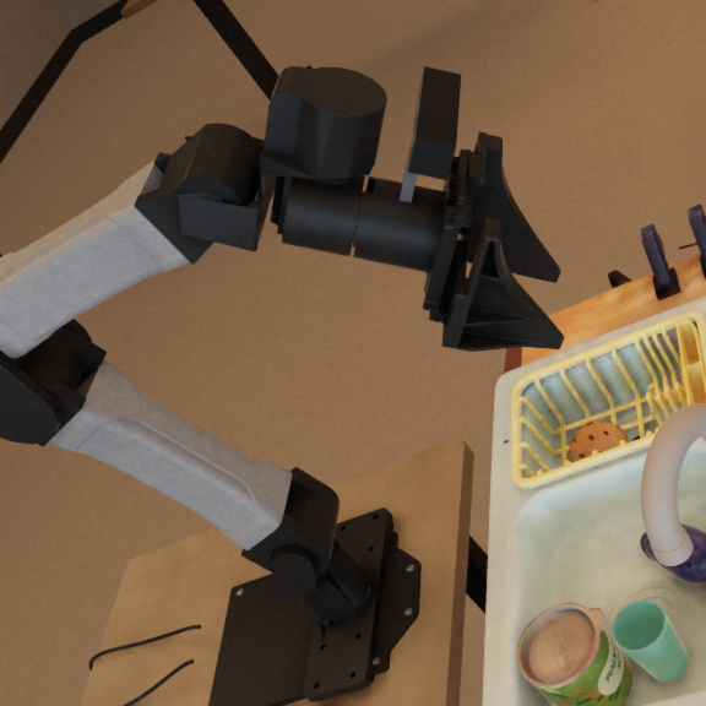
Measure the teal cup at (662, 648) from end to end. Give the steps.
Physical size ≈ 6.2 cm
Endpoints: (622, 608), (685, 671)
Size in pixels = sqrt((685 - 622)^2 + (671 - 608)^2) = 89 px
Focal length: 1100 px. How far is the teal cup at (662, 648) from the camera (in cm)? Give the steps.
Depth = focal length * physical size / size in pixels = 1100 * 6.2 / 89 = 76.6 cm
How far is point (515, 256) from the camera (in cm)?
81.8
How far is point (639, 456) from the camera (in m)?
0.85
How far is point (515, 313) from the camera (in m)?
0.75
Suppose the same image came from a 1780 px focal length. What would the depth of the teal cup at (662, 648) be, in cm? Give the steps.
Depth = focal length * physical size / size in pixels = 1780 * 6.2 / 89 = 124.0 cm
